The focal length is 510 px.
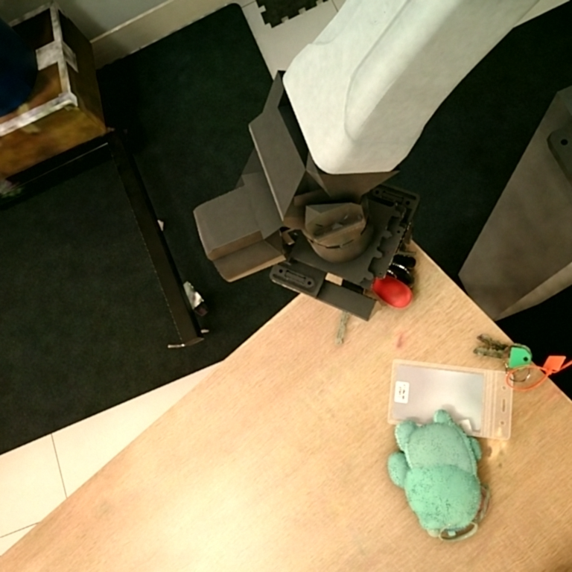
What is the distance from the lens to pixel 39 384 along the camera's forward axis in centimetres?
145.6

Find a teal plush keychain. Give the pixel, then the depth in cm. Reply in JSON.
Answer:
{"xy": [431, 486], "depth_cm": 46.4}

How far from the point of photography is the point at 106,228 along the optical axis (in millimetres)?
1510

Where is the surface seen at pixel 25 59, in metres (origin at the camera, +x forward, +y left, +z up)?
(1.244, 0.637, 0.555)

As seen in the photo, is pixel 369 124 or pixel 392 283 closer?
pixel 369 124

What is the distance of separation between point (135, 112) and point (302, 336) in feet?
4.154

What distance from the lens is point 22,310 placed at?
1515 mm

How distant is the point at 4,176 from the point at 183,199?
50.9 cm

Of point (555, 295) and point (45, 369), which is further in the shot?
point (45, 369)

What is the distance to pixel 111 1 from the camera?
1446mm

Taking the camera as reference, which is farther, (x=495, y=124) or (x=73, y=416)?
(x=73, y=416)

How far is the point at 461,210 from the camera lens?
130.4 cm

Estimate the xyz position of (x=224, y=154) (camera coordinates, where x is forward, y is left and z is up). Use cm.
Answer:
(147.6, 17.8, 38.2)

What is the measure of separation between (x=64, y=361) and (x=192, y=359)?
389mm

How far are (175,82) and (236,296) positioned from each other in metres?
0.708

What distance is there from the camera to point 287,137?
0.281 metres

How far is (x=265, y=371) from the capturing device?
1.837ft

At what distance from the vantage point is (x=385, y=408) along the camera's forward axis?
1.726 feet

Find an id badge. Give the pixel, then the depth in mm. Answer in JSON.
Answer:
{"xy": [482, 389], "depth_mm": 508}
